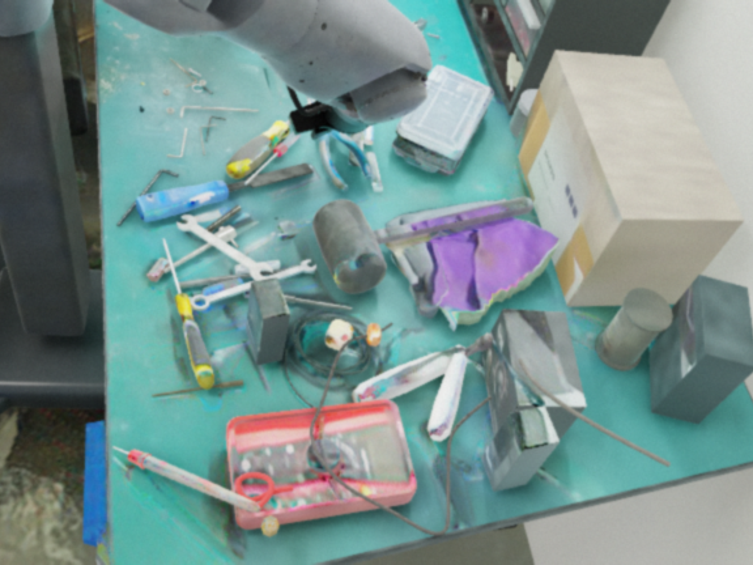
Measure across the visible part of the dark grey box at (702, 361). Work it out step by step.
Actual size ≈ 16.8 cm
Opposite edges: (700, 274), (704, 417)
Size in pixels = √((704 - 700)² + (417 - 274)²) = 143 px
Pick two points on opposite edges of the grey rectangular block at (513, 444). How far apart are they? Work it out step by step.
Actual size ≈ 5.7 cm
Opposite edges: (498, 432), (540, 466)
Size in pixels = √((540 - 498)² + (466 - 432)²) = 54 px
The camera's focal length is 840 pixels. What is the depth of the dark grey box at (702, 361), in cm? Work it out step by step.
Depth = focal length × actual size / size in pixels = 840 × 16.8 / 143 = 98.7 cm
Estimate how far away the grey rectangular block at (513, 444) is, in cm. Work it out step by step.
Depth = focal length × actual size / size in pixels = 840 × 5.7 / 54 = 88.7 cm
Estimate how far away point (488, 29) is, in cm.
133.8
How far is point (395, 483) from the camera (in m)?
0.832
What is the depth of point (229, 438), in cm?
81.4
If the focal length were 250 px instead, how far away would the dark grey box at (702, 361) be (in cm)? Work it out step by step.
Depth = focal length × actual size / size in pixels = 250 × 16.8 / 143 = 29.4 cm
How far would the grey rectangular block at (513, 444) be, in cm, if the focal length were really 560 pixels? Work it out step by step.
Depth = focal length × actual size / size in pixels = 560 × 5.7 / 54 = 59.1 cm
